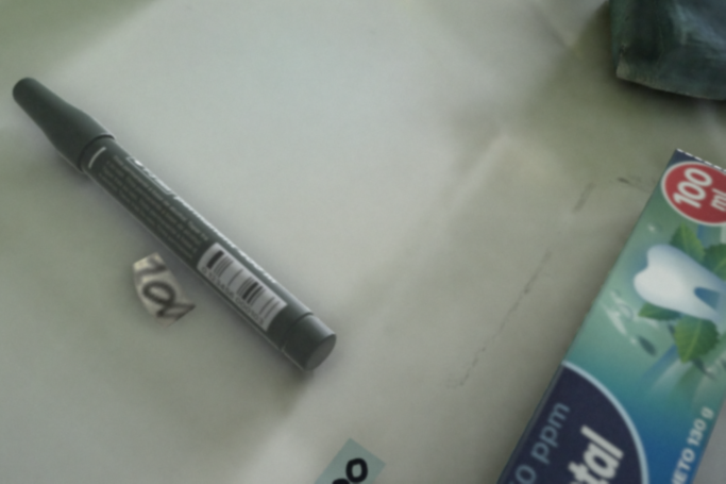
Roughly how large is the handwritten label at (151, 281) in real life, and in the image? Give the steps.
Actual span ≈ 2.3 cm
Edge pixels: (137, 261), (178, 318)
Span in the image = sqrt((178 - 137)^2 + (318 - 261)^2) = 70 px
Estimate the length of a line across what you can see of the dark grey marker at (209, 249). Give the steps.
Actual span ≈ 1.5 cm
Edge pixels: (191, 270), (223, 234)
Span in the image = sqrt((223 - 191)^2 + (270 - 234)^2) = 48 px
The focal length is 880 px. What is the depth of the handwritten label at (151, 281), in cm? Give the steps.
Distance from the camera = focal length * actual span / span in the image = 880 * 2.3 / 70 = 28.9 cm
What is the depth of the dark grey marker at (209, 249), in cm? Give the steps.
Distance from the camera = focal length * actual span / span in the image = 880 * 1.5 / 48 = 27.5 cm
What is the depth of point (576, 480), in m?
0.210
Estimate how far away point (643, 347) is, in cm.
23.5
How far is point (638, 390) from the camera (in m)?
0.226
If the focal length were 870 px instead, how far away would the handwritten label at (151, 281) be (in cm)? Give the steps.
Distance from the camera = focal length * actual span / span in the image = 870 * 2.3 / 70 = 28.6 cm
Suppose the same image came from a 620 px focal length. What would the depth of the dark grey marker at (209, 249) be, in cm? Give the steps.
Distance from the camera = focal length * actual span / span in the image = 620 * 1.5 / 48 = 19.4 cm
